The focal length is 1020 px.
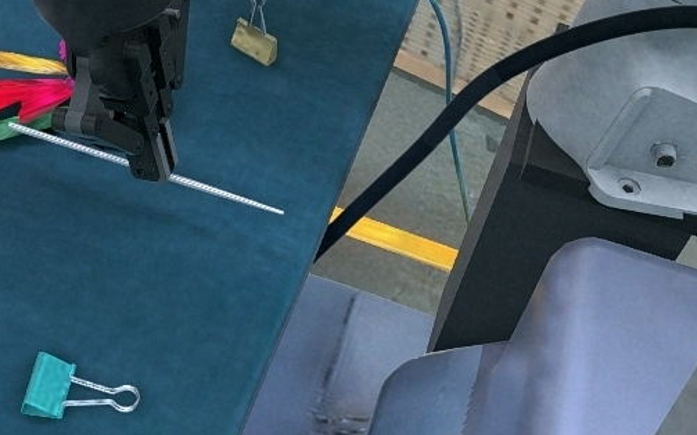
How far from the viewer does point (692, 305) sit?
621 millimetres

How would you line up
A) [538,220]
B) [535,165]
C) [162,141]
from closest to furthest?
[162,141] → [535,165] → [538,220]

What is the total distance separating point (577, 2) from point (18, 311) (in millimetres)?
1249

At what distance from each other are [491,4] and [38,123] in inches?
46.14

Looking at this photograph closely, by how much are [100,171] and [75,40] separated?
0.166 meters

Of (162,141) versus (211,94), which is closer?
(162,141)

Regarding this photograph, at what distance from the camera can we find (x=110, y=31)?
495mm

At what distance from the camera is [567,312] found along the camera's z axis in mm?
609

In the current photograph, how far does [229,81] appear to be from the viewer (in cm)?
72.9

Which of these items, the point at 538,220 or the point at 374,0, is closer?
the point at 538,220

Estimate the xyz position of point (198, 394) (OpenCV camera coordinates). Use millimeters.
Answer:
(-82, 97, 560)

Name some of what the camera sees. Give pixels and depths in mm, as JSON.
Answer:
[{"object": "thin rod", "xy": [29, 132], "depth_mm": 620}, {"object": "pale yellow binder clip", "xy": [240, 40], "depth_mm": 748}, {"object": "teal binder clip", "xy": [53, 403], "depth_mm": 537}]

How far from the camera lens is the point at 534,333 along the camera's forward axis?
24.61 inches

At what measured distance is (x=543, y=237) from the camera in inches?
30.28

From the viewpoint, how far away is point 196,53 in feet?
2.436

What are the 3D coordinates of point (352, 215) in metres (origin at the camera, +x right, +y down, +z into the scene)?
(0.003, -0.001, 0.698)

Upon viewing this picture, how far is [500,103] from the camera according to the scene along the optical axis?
5.955ft

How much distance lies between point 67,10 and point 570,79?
0.358 m
